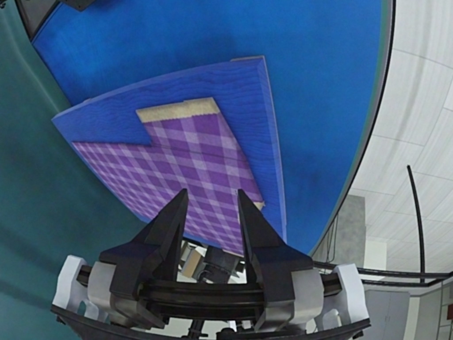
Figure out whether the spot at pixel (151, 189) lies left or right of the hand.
I'm going with left.
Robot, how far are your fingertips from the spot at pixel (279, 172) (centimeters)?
It measures 9.1 cm.
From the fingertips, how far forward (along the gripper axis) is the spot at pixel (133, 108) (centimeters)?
About 9.2 cm.
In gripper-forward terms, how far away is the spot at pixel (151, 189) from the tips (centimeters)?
The spot at pixel (151, 189) is 15.2 cm ahead.
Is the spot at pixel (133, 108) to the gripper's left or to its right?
Left!
